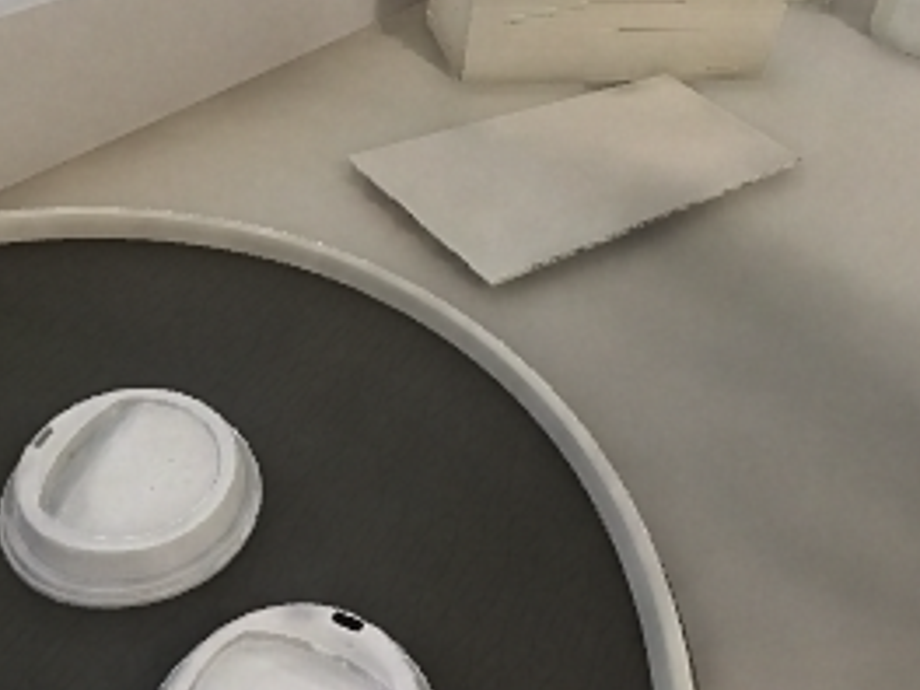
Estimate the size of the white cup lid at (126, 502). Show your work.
Physical span ≈ 8.4 cm
Edge pixels: (38, 591), (216, 413)
Span in pixels = √((216 - 38)² + (591 - 413)²) = 252 px
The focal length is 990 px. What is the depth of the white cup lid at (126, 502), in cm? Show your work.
Distance from the camera = focal length · physical span / span in pixels = 990 · 8.4 / 252 = 33.0 cm
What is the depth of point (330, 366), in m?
0.43
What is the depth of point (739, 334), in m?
0.52
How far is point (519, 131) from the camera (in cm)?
64.4
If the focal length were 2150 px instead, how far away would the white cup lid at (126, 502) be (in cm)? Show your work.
Distance from the camera = focal length · physical span / span in pixels = 2150 · 8.4 / 252 = 71.7 cm
